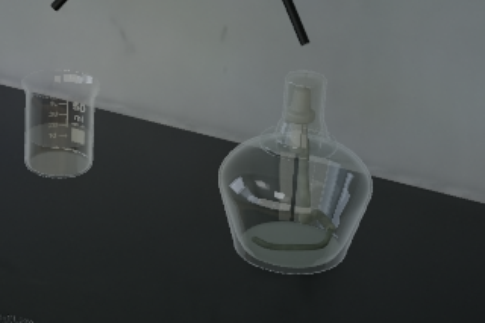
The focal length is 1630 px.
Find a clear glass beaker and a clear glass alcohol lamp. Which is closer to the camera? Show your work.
Clear glass beaker: pixel (71, 99), depth ≈ 106.3 cm
Clear glass alcohol lamp: pixel (319, 211), depth ≈ 94.6 cm
Compare the depths: 94.6 < 106.3
Closer to the camera: clear glass alcohol lamp
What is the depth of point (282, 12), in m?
1.132
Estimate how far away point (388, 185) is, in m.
1.096
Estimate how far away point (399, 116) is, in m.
1.114
